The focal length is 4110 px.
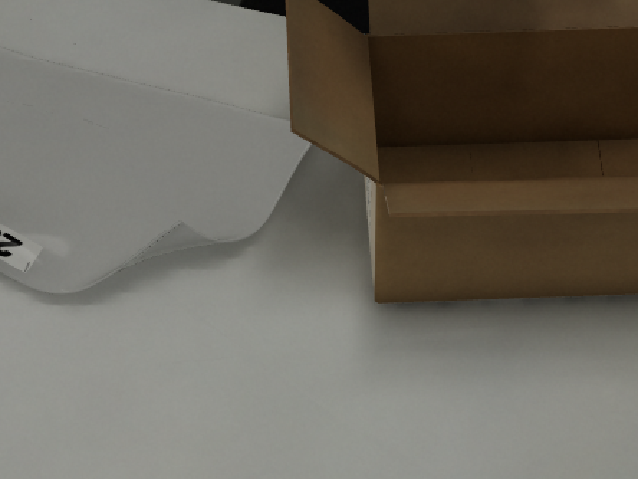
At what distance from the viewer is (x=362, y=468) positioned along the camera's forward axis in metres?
2.41

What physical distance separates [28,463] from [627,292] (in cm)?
38.4

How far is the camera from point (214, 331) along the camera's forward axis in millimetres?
2493

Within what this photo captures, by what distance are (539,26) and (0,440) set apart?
42.3 cm

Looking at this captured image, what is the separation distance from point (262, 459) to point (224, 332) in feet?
0.35

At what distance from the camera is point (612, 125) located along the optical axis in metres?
2.60

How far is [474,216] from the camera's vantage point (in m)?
2.46

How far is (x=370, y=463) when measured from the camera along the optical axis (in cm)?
241.7

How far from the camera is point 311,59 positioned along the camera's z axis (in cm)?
246.4

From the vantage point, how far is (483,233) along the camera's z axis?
8.102 feet

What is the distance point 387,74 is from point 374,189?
12.1cm

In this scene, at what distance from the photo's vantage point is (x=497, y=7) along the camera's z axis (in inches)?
99.94

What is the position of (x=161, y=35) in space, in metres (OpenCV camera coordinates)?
(-0.103, -0.133, 2.683)

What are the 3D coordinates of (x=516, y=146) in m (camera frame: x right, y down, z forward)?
(0.125, -0.059, 2.600)
